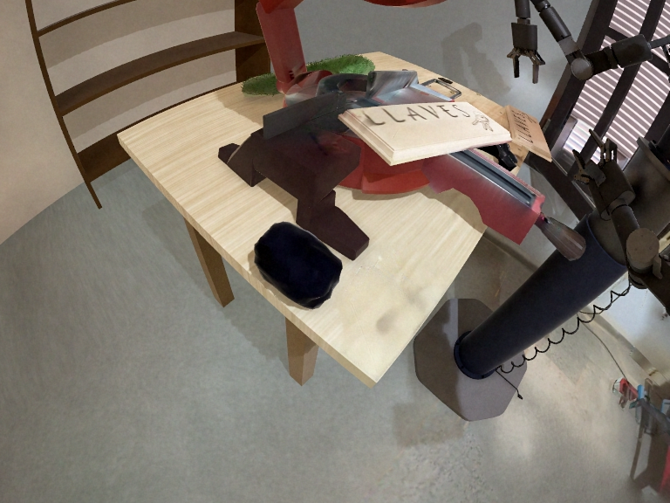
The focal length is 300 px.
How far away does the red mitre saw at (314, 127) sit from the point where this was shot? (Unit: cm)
About 39.6 centimeters.
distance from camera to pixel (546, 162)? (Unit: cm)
About 108.2 centimeters.
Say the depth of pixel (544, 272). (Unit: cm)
About 67.3 centimeters.
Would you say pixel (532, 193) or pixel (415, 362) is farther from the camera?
Pixel (415, 362).
